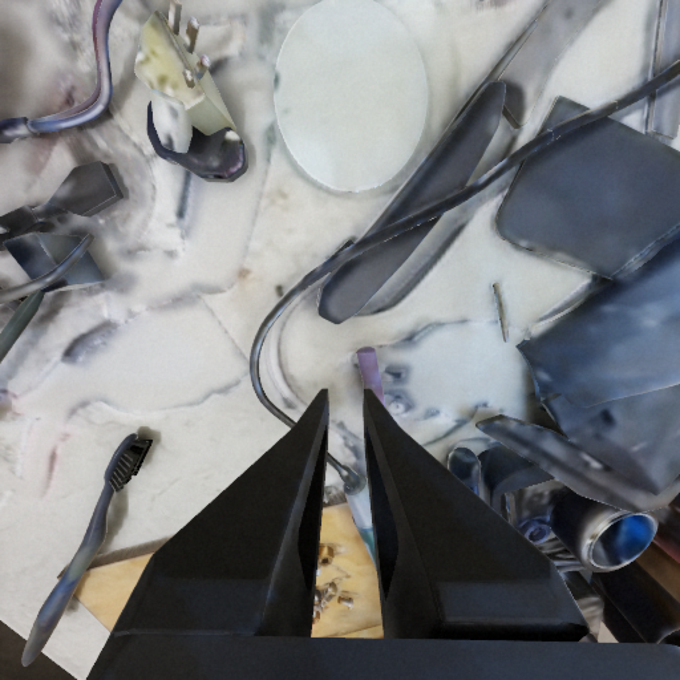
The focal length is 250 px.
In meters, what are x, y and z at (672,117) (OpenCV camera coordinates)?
(0.149, -0.099, 0.112)

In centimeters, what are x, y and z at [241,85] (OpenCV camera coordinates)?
(-3.8, -9.7, 9.5)

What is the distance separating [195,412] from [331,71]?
0.537ft

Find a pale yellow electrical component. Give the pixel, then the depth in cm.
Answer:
[182,88], 7.7 cm

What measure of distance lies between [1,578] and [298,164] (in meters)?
0.306

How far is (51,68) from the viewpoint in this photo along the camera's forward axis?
0.088m

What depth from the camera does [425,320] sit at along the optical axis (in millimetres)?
134

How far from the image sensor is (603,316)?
119 millimetres

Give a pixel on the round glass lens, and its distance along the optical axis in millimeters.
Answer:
(351, 113), 96 millimeters

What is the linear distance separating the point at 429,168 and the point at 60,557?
0.993ft

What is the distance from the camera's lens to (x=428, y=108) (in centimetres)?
10.4

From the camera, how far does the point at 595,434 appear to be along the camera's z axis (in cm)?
13.4

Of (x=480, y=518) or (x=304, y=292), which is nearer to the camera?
(x=480, y=518)

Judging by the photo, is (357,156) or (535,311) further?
(535,311)

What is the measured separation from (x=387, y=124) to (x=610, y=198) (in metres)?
0.111

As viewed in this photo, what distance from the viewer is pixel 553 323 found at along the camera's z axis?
0.433 feet

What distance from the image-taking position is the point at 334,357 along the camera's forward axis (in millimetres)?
135

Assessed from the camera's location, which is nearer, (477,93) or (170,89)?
(170,89)

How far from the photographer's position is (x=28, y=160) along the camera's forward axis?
95 mm
